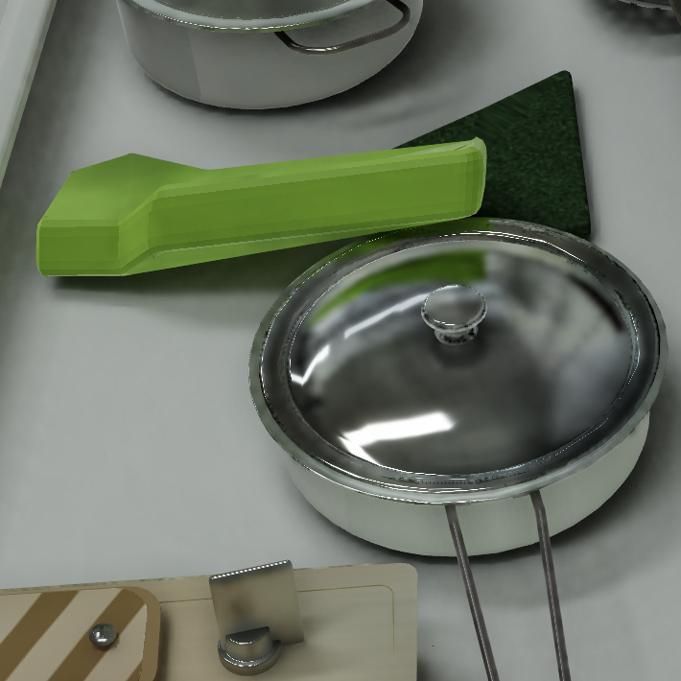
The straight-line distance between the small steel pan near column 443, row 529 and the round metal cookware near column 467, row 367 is 1.5 inches.
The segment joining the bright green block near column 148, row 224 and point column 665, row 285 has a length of 5.3 inches.
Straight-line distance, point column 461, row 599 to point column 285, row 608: 2.6 inches.
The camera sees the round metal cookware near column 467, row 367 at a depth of 26.2 inches.
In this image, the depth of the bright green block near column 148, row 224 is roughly 28.6 inches.
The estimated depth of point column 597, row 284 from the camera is 27.3 inches.
